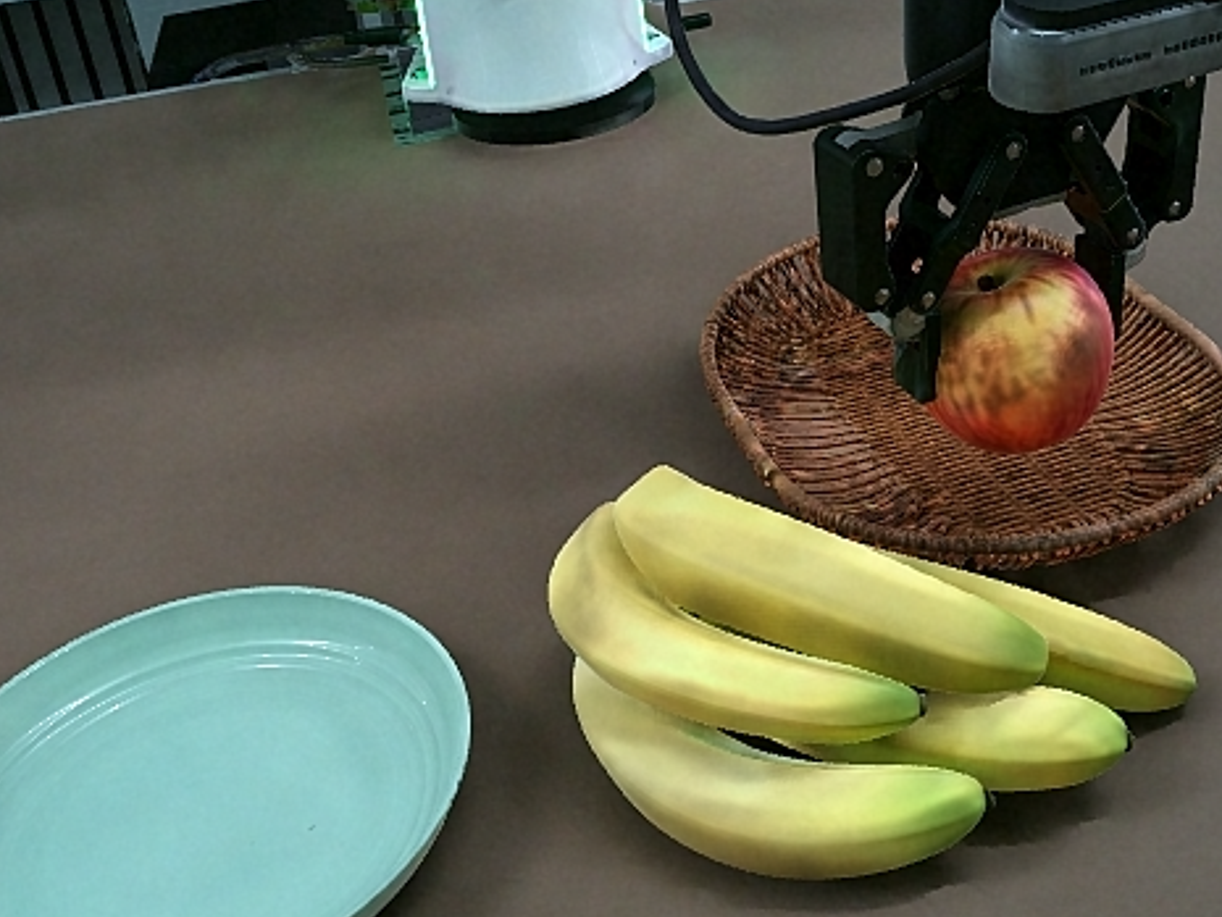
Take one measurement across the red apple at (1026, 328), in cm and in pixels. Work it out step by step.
Physical span ≈ 7.4 cm
Edge pixels: (1010, 453), (1037, 247)
Apparent span = √((1037 - 1010)² + (453 - 247)²) = 208 px
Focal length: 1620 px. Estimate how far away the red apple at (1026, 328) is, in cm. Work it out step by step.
Distance = focal length · physical span / apparent span = 1620 · 7.4 / 208 = 57.6 cm
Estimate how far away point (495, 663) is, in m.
0.632
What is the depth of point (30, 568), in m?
0.729
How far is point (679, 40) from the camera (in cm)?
61.0
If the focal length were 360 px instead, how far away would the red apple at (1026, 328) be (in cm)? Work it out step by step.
Distance = focal length · physical span / apparent span = 360 · 7.4 / 208 = 12.8 cm
